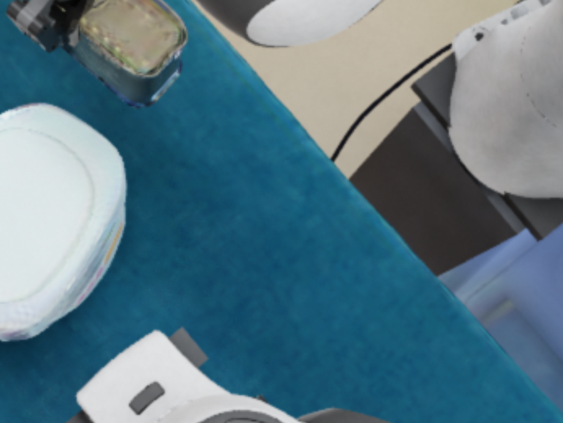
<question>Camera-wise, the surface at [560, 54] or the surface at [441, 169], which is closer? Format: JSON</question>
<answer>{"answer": "surface at [560, 54]"}</answer>
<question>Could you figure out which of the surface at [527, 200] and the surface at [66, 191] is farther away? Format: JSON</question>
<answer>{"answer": "surface at [527, 200]"}</answer>
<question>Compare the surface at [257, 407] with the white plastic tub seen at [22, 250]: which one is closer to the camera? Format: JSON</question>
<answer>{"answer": "surface at [257, 407]"}</answer>
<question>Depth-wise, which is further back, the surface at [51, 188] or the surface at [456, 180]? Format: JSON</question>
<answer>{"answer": "surface at [456, 180]"}</answer>
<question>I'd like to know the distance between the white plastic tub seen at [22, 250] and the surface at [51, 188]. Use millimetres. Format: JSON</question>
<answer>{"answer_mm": 51}</answer>
